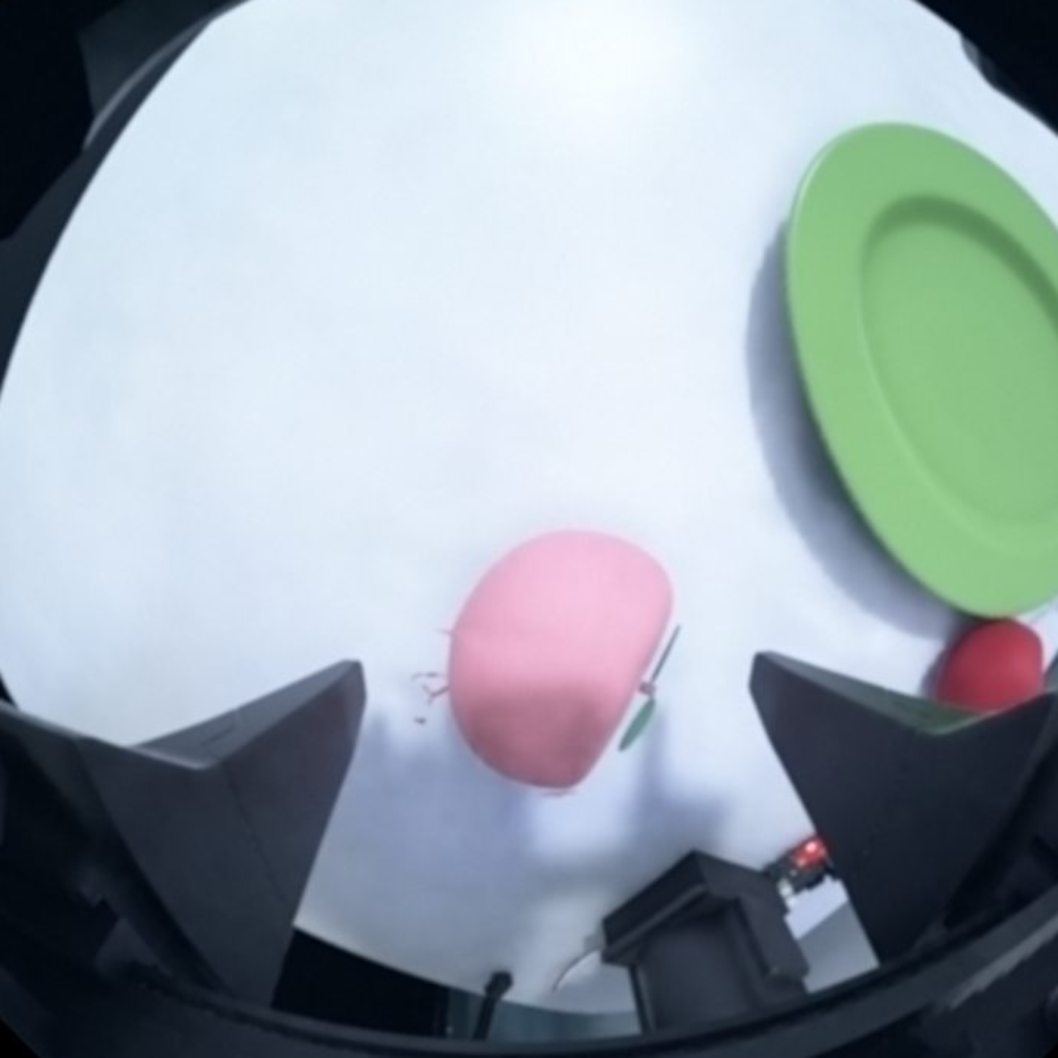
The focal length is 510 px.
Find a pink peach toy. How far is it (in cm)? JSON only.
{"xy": [574, 682], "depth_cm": 9.2}
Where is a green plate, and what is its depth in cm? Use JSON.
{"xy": [952, 342], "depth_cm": 13.2}
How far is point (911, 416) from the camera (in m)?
0.14
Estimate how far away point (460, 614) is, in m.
0.12
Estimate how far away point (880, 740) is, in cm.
6.3
